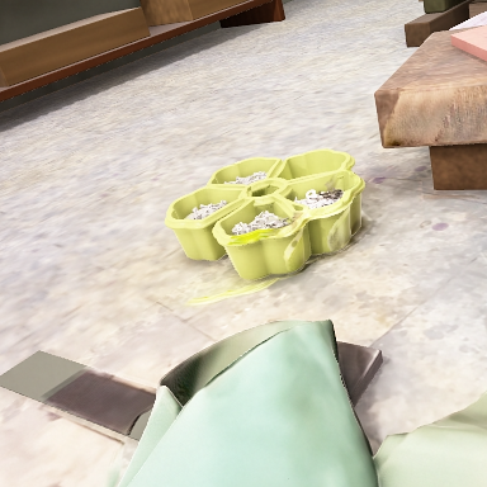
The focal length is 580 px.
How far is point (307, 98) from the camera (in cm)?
117.1
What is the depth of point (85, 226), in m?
0.84
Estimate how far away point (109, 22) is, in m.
1.76
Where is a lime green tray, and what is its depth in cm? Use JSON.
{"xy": [305, 235], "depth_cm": 58.8}
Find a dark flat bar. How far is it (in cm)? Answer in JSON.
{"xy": [77, 395], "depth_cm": 49.6}
